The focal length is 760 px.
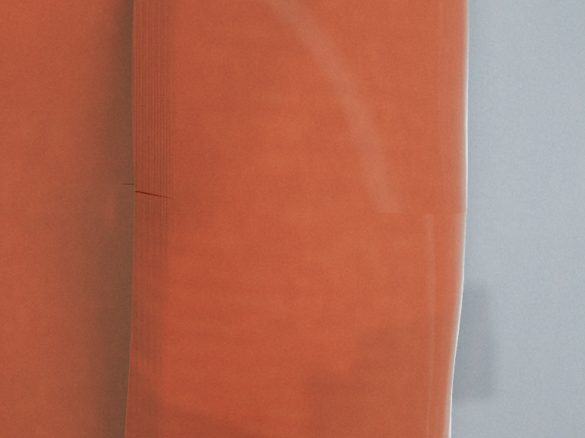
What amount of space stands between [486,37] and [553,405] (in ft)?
0.21

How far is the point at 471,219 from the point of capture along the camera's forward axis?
12.9 centimetres

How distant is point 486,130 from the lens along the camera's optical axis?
0.13 meters

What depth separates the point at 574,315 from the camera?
0.446ft

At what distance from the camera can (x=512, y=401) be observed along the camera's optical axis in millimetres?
134

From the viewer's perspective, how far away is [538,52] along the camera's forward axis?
0.13 m

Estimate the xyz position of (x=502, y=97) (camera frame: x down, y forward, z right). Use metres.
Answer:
(-0.020, 0.129, 0.035)

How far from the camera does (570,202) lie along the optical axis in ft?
0.44

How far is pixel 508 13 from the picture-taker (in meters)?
0.13

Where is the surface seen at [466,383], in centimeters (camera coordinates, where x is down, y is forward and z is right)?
(2.8, 13.1, 2.9)

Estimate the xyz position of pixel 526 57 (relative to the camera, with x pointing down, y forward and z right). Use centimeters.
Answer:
(-2.7, 12.9, 3.9)

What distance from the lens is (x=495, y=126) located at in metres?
0.13

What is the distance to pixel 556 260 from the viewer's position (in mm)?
134
